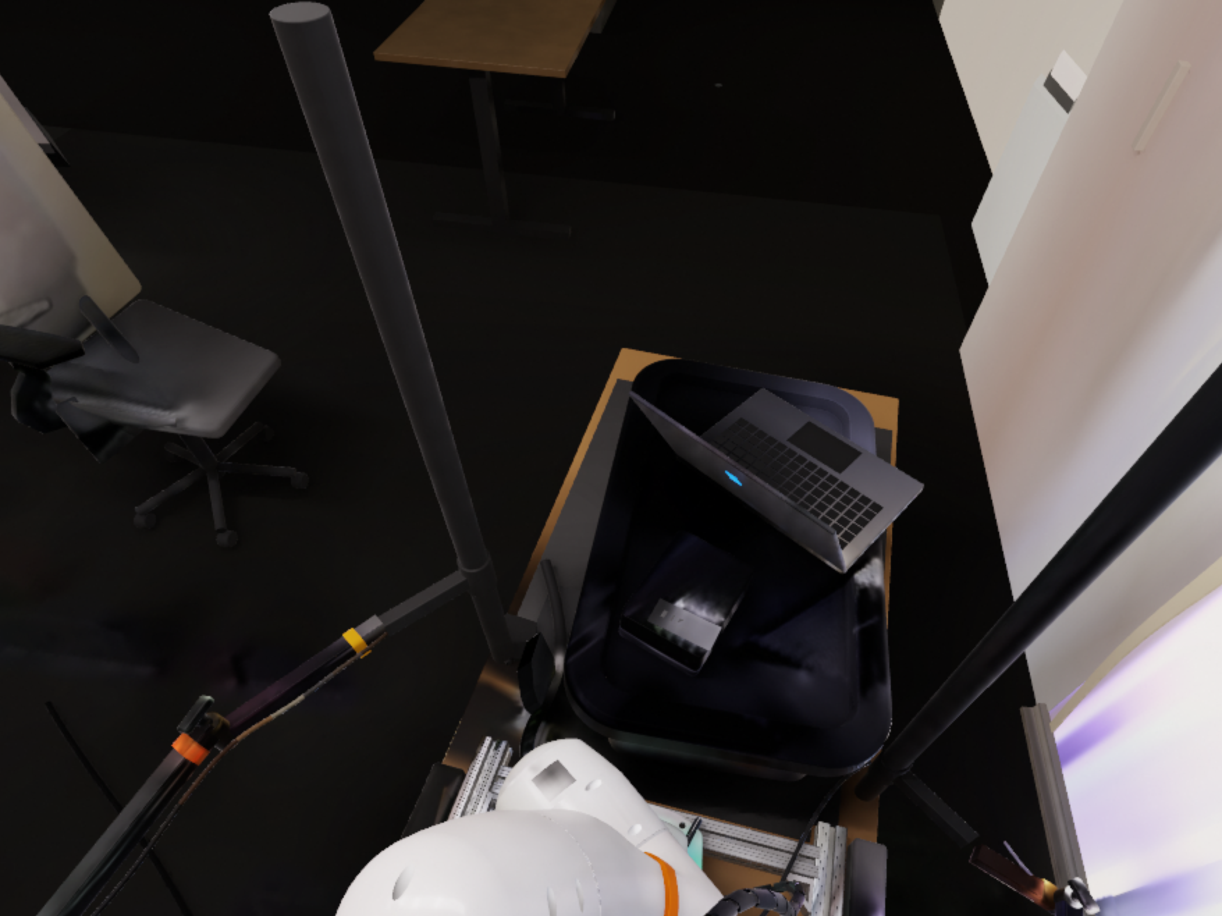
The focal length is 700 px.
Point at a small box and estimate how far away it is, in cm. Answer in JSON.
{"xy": [668, 628], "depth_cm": 83.0}
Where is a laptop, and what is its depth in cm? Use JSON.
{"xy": [778, 460], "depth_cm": 105.0}
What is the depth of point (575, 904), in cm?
35.0
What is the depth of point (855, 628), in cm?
89.9
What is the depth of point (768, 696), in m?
0.851
